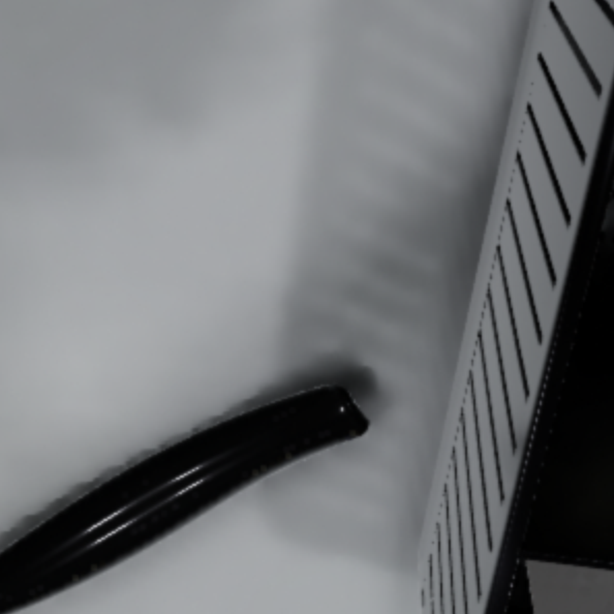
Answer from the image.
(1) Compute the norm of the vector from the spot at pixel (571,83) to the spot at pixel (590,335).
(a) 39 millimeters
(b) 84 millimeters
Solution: (b) 84 millimeters
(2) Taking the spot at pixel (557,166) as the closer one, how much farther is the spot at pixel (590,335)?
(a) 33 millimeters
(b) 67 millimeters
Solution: (b) 67 millimeters
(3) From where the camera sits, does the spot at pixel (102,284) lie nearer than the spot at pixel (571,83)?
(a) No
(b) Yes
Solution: (a) No
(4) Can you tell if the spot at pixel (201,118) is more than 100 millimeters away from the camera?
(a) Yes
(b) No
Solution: (a) Yes
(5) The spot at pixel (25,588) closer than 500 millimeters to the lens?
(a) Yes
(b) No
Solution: (a) Yes
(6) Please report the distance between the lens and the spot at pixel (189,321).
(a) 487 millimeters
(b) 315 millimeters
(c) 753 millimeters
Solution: (b) 315 millimeters
